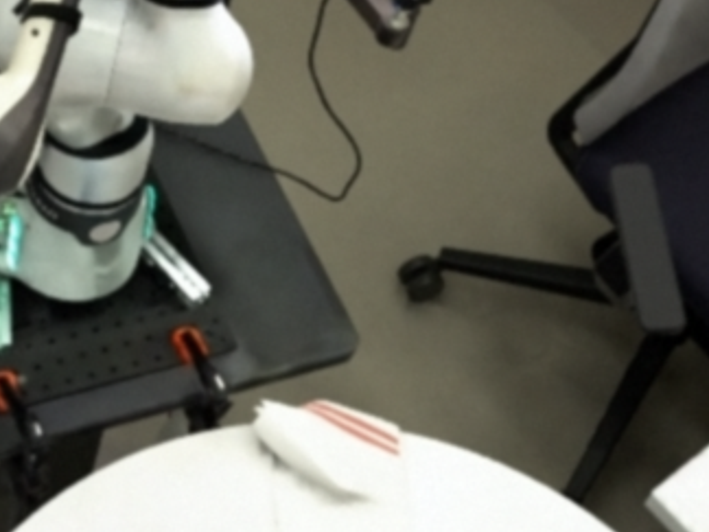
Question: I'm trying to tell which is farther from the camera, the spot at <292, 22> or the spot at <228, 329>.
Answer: the spot at <292, 22>

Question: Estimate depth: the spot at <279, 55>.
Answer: 370 cm

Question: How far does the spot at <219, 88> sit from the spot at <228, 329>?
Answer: 41 cm

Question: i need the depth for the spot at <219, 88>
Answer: 214 cm

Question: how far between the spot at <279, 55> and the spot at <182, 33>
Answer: 159 cm

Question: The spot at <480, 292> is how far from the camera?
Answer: 354 cm

